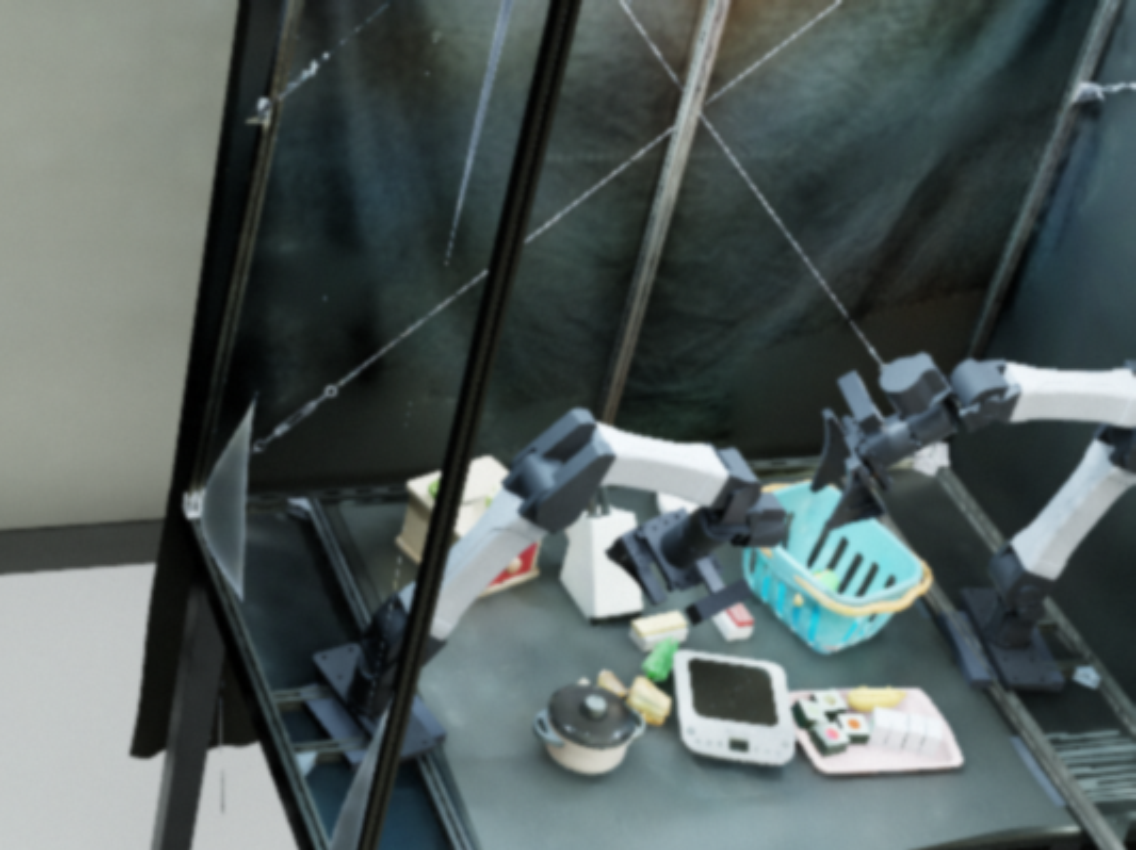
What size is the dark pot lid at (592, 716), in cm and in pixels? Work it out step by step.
Real size ≈ 11.3 cm
Edge pixels: (552, 696), (632, 736)
Size in the image = √((632 - 552)² + (736 - 696)²) = 89 px
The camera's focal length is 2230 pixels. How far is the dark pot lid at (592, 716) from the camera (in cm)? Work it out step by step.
Distance = focal length · real size / size in the image = 2230 · 11.3 / 89 = 283.1 cm
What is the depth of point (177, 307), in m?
3.82
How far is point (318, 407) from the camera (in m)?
3.06
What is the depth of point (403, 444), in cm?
315.3
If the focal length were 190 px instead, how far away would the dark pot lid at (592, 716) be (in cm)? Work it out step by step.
Distance = focal length · real size / size in the image = 190 · 11.3 / 89 = 24.1 cm
